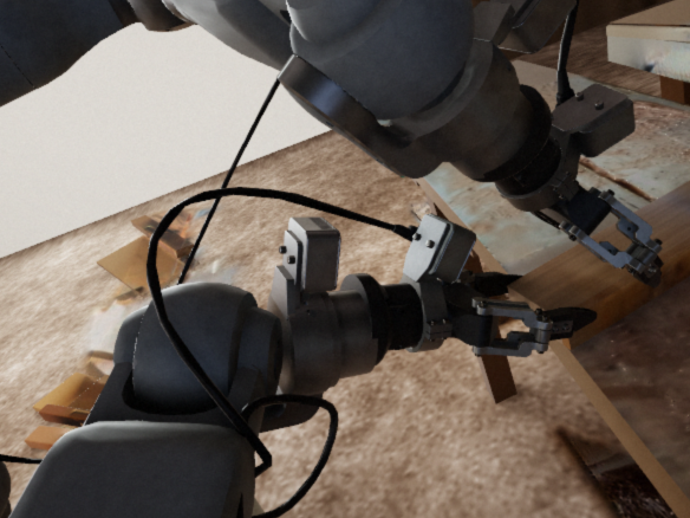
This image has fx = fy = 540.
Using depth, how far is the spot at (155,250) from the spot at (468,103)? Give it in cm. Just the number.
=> 18.7
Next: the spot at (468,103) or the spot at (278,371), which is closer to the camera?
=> spot at (468,103)
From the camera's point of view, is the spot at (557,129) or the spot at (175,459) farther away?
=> spot at (557,129)
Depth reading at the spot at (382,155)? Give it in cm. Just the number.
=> 30.7
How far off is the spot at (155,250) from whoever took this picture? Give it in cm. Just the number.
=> 30.3
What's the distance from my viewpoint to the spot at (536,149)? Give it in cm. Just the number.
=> 32.5
